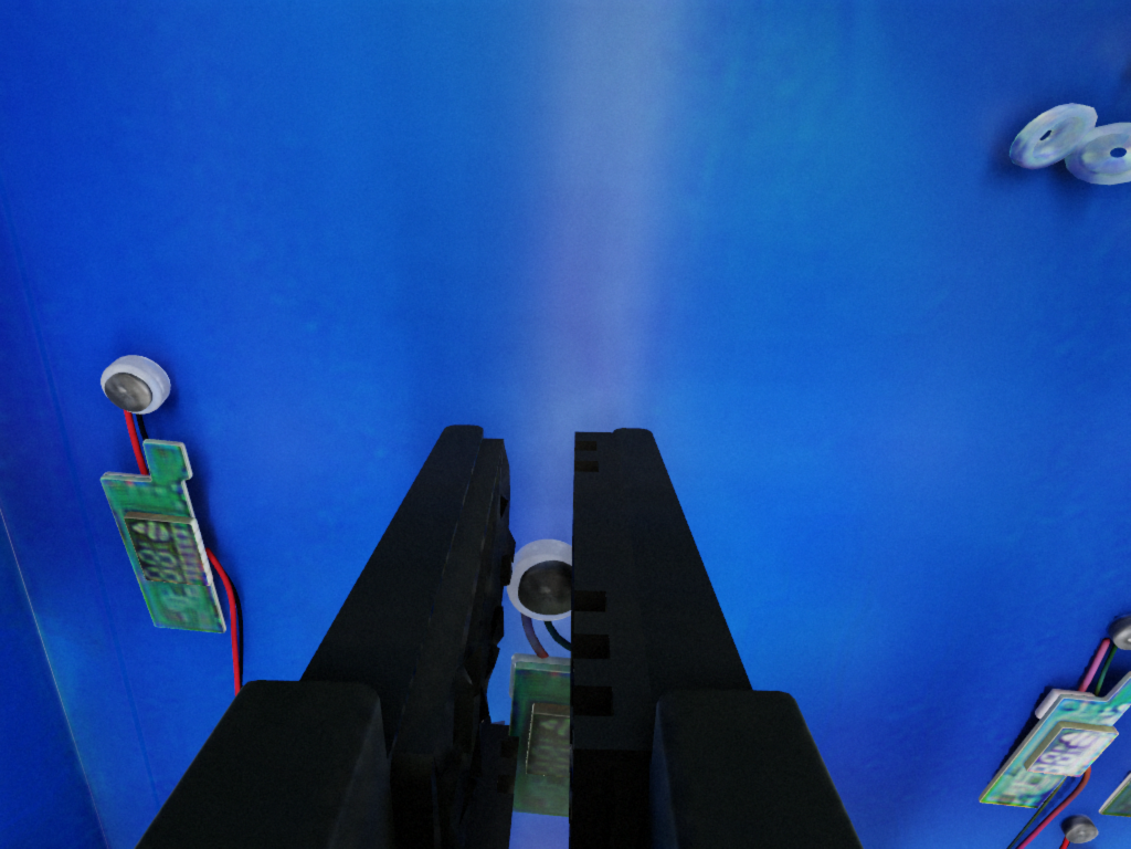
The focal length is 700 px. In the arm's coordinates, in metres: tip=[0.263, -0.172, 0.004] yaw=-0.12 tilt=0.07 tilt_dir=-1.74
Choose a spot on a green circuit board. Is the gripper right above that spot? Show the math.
Green circuit board: pixel (1088, 734)
Where the gripper would land: (557, 364)
Error right in the image ~ 0.096 m
Error up in the image ~ -0.068 m
Image right, in the arm's axes = (cos(yaw), sin(yaw)) = (cos(-0.12), sin(-0.12)) = (0.993, -0.120)
Image up, in the arm's axes = (-sin(yaw), cos(yaw)) = (0.120, 0.993)
Move = error right * image right + error up * image up = 0.096 * (0.993, -0.120) + (-0.068) * (0.120, 0.993) = (0.087, -0.079) m
Goal = tip + move = (0.263, -0.172) + (0.087, -0.079) = (0.350, -0.251) m
Distance to move = sqrt(0.087**2 + (-0.079)**2) = 0.118 m
Lined up (within 0.02 m)? 0.118 >= 0.02, so no
